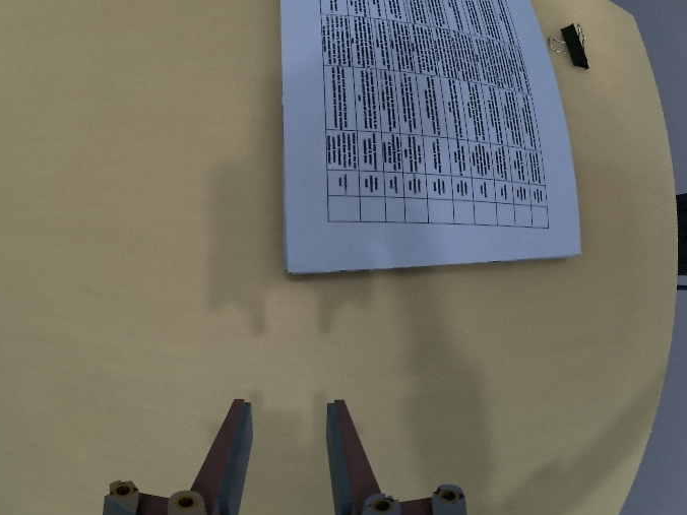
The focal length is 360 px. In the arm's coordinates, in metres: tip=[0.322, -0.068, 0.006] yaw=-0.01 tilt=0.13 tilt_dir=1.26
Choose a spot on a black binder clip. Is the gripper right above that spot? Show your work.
Black binder clip: pixel (567, 33)
Spot straight below the gripper: (287, 368)
Error right in the image ≈ 0.263 m
Error up in the image ≈ 0.277 m
Image right, in the arm's axes = (cos(yaw), sin(yaw)) = (cos(-0.01), sin(-0.01)) = (1.000, -0.010)
Image up, in the arm's axes = (-sin(yaw), cos(yaw)) = (0.010, 1.000)
Move = error right × image right + error up × image up = 0.263 × (1.000, -0.010) + 0.277 × (0.010, 1.000) = (0.266, 0.274) m
Target = tip + move = (0.322, -0.068) + (0.266, 0.274) = (0.588, 0.206) m
Length of the move = √(0.266² + 0.274²) = 0.382 m
Lined up (within 0.02 m)? 0.382 ≥ 0.02, so no
